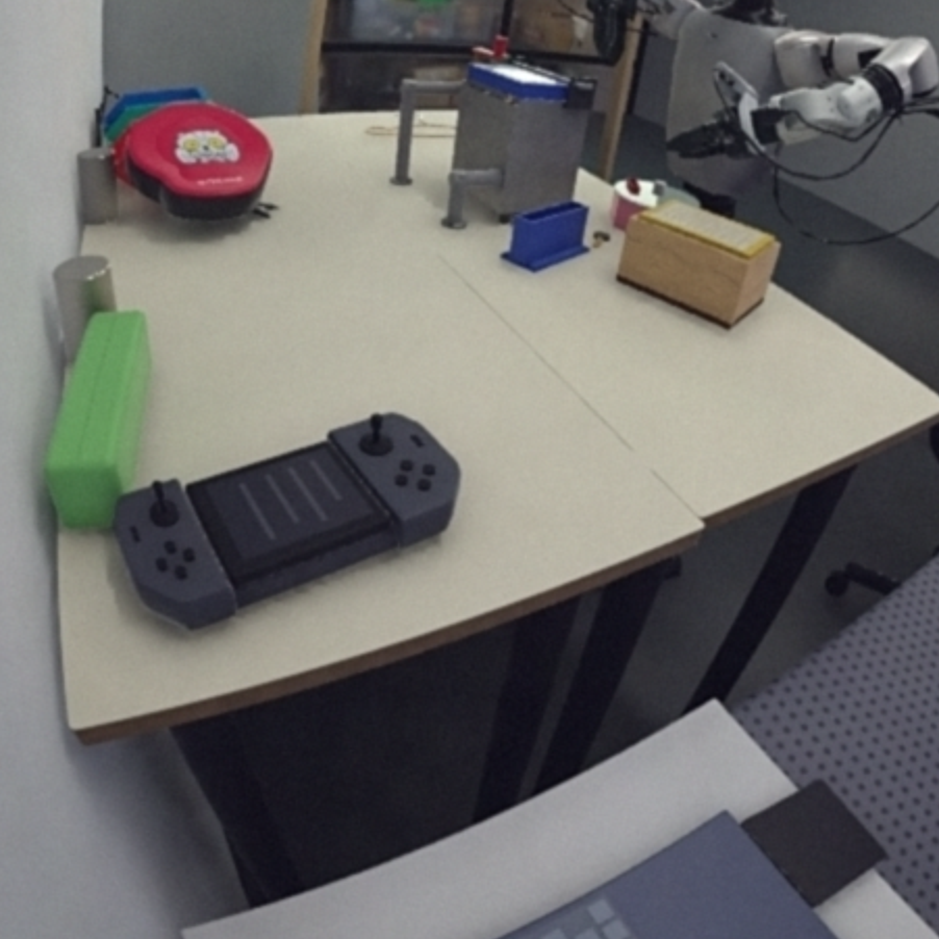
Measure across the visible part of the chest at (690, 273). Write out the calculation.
Physical size ≈ 17.6 cm
Edge pixels: (620, 259), (768, 289)
Size in the image = √((768 − 620)² + (289 − 259)²) = 151 px
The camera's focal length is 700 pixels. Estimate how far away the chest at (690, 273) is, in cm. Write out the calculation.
Distance from the camera = focal length × physical size ÷ size in the image = 700 × 17.6 ÷ 151 = 81.6 cm
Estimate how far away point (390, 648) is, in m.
0.349
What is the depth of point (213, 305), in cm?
61.4
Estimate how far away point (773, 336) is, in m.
0.734
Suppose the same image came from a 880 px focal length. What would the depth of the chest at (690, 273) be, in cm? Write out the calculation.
Distance from the camera = focal length × physical size ÷ size in the image = 880 × 17.6 ÷ 151 = 102.6 cm
